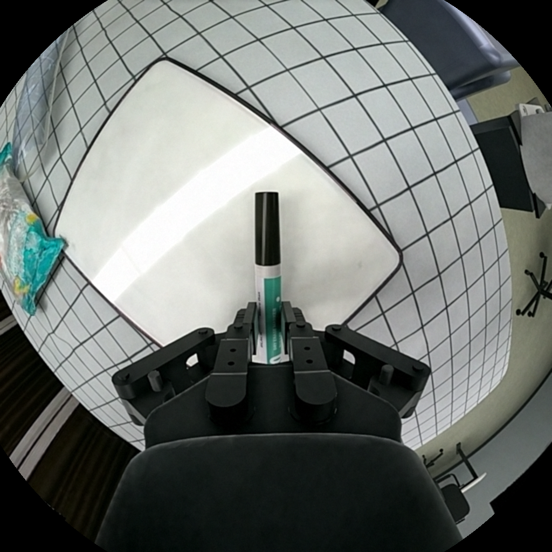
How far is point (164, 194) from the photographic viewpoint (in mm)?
157

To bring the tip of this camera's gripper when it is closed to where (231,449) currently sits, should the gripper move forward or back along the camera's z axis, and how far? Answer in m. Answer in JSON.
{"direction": "back", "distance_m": 0.130}

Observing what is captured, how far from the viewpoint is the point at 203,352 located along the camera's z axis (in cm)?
10.5

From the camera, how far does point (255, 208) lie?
5.04 inches

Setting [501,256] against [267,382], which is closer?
[267,382]

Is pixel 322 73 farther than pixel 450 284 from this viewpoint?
No

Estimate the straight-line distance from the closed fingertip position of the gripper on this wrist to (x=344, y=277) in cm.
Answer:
7.4

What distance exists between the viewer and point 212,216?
0.539 ft

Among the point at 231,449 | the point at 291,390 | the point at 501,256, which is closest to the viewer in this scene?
the point at 231,449

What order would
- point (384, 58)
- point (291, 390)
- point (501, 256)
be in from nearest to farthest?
1. point (291, 390)
2. point (384, 58)
3. point (501, 256)

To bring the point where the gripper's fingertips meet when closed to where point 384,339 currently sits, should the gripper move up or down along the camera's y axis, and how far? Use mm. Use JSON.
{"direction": "down", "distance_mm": 38}

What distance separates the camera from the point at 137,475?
0.80 inches

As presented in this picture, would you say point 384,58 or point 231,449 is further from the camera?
point 384,58

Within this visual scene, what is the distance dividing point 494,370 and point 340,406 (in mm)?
476

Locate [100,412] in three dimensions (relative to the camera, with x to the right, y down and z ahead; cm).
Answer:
(-31.0, 24.1, 25.3)

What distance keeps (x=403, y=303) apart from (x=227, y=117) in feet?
0.764

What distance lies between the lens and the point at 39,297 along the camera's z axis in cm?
18.6

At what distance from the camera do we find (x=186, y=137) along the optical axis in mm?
144

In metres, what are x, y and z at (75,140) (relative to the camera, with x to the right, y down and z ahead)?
(-0.213, -0.143, 0.135)

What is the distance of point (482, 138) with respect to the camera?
19.6 cm

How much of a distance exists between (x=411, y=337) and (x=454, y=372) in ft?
0.480

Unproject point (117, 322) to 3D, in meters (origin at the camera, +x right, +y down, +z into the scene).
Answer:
(-0.173, 0.051, 0.198)

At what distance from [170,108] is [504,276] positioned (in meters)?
0.440

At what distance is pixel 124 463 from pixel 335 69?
76.1 centimetres

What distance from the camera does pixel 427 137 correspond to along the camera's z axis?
0.150m

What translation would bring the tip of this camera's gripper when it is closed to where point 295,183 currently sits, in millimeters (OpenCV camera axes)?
(19, -99, 5)

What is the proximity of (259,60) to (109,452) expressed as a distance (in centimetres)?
70.6
